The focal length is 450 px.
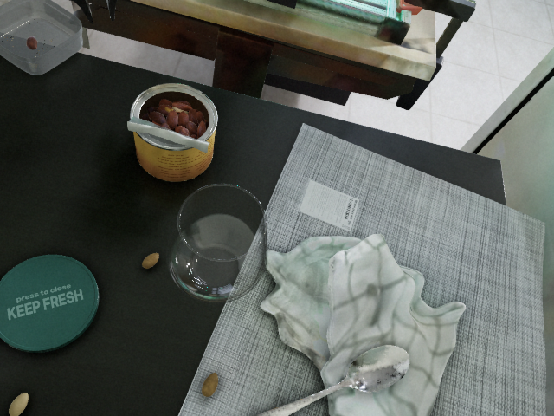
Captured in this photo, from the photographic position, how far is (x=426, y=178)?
557 millimetres

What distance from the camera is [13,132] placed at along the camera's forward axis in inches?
18.94

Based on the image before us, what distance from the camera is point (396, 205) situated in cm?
52.9

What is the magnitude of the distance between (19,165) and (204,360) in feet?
0.905

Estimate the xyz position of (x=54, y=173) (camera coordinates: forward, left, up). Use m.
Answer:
(0.467, 0.231, 0.035)

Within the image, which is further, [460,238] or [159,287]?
[460,238]

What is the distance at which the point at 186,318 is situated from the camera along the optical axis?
421 mm

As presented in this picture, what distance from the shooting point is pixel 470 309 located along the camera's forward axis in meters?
0.481

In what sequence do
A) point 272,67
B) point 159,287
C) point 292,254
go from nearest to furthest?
point 159,287 < point 292,254 < point 272,67

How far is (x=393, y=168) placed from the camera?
1.822 feet

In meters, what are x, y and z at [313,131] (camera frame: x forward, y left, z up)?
(0.559, -0.046, 0.095)

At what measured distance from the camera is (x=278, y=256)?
0.458 meters

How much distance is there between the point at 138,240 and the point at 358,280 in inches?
8.60

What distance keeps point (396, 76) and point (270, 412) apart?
545 millimetres

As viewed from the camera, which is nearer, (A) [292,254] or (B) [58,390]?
(B) [58,390]

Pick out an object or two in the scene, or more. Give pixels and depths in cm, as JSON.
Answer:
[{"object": "round green disc", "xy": [57, 315], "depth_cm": 39.4}, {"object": "clear round glass", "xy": [218, 252], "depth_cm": 45.2}, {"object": "almond", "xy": [210, 387], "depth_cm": 38.7}, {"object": "spoon", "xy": [364, 378], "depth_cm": 41.2}, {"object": "yellow tin", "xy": [168, 153], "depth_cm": 44.2}]

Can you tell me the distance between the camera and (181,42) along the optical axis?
2.430 feet

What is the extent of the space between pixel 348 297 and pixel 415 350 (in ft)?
0.288
